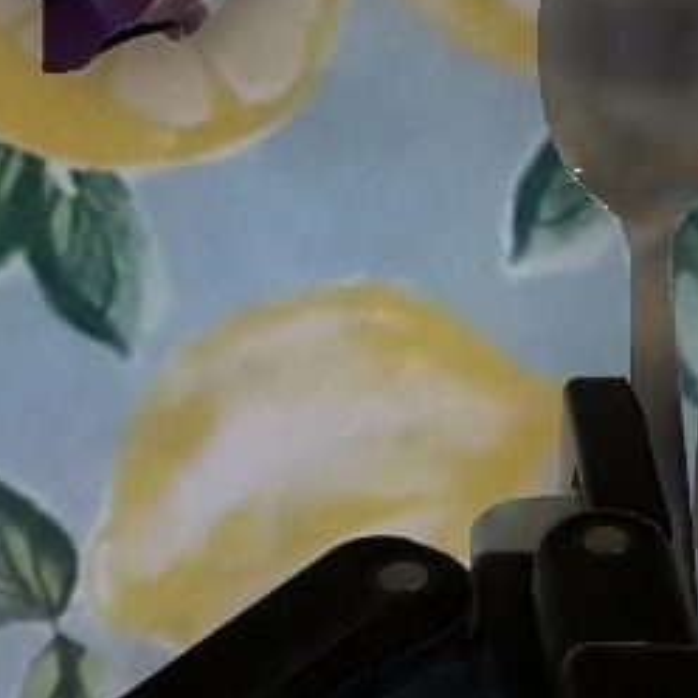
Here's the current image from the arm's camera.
the spot at pixel (66, 296) camera range (m): 0.246
the spot at pixel (578, 285) to the spot at pixel (63, 80) straight line (m): 0.099
the spot at pixel (173, 620) or the spot at pixel (513, 567) farther away: spot at pixel (173, 620)
farther of the spot at pixel (156, 612) and the spot at pixel (294, 592): spot at pixel (156, 612)
the spot at pixel (63, 80) observed depth (m): 0.248
the spot at pixel (578, 285) distance from lens (m): 0.245
spatial distance the spot at pixel (156, 612) to the spot at pixel (294, 592) (m): 0.135
